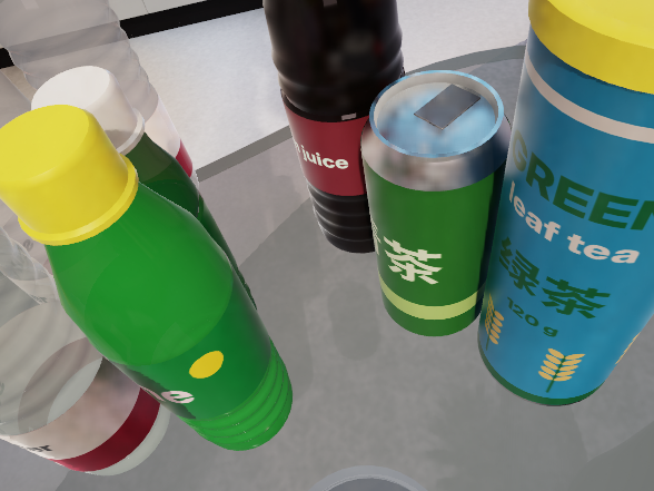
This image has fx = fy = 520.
Question: What is the true 3D distance from the green bottle at x=159, y=316 to pixel x=551, y=276 (cm)?
Answer: The distance is about 12.6 centimeters.

Question: What is the true 3D distance from pixel x=626, y=147 to pixel x=505, y=292 (cm)?
Answer: The distance is about 9.3 centimeters.

Question: What is the true 3D distance from pixel x=301, y=21 to pixel x=476, y=21 (cm)?
Answer: The distance is about 104.8 centimeters.

Question: What is the true 3D distance from pixel x=568, y=208 to pixel x=301, y=11 (cm)?
Answer: The distance is about 12.2 centimeters.

Question: How far does the camera sit from the green bottle at x=159, y=316 (cm)?
Answer: It's roughly 15.5 centimeters from the lens.

Question: When you look at this picture and think about how far things are from the camera, which would you say is nearer, pixel x=626, y=147 or pixel x=505, y=292?
Answer: That's pixel x=626, y=147.

